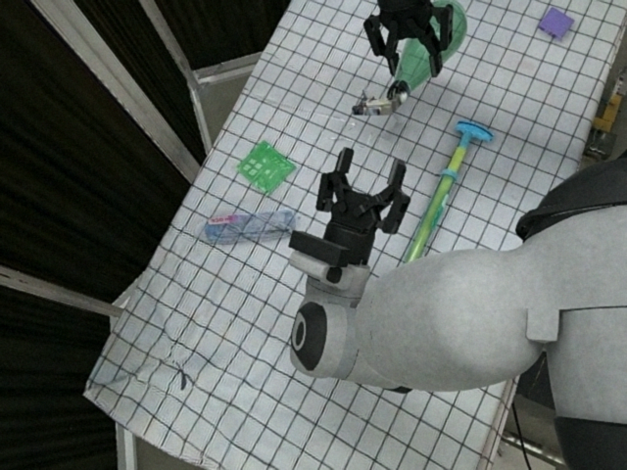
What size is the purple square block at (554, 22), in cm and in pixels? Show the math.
Actual span ~ 5.8 cm
Endpoints: (544, 16), (567, 31)
Span in the image = sqrt((567 - 544)**2 + (31 - 16)**2) = 27 px
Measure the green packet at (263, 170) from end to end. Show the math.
Actual span ~ 8.8 cm
Endpoints: (252, 184), (278, 152)
Span in the image = sqrt((278 - 252)**2 + (184 - 152)**2) = 41 px
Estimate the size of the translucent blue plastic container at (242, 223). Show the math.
Actual span ~ 20.7 cm
Endpoints: (195, 231), (295, 221)
Span in the image = sqrt((295 - 195)**2 + (231 - 221)**2) = 100 px
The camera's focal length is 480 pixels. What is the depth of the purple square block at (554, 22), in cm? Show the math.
Depth = focal length * actual span / span in the image = 480 * 5.8 / 27 = 103.1 cm
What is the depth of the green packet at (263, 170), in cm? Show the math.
Depth = focal length * actual span / span in the image = 480 * 8.8 / 41 = 103.0 cm
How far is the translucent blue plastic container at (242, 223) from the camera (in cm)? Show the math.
Depth = focal length * actual span / span in the image = 480 * 20.7 / 100 = 99.4 cm
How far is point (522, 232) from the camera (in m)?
0.369
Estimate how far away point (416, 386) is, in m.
0.382
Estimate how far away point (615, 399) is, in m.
0.268
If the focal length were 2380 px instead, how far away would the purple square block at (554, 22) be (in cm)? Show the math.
Depth = focal length * actual span / span in the image = 2380 * 5.8 / 27 = 511.3 cm
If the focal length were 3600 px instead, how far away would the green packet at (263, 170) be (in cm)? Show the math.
Depth = focal length * actual span / span in the image = 3600 * 8.8 / 41 = 772.7 cm
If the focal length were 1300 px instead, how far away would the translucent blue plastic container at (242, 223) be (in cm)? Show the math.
Depth = focal length * actual span / span in the image = 1300 * 20.7 / 100 = 269.1 cm
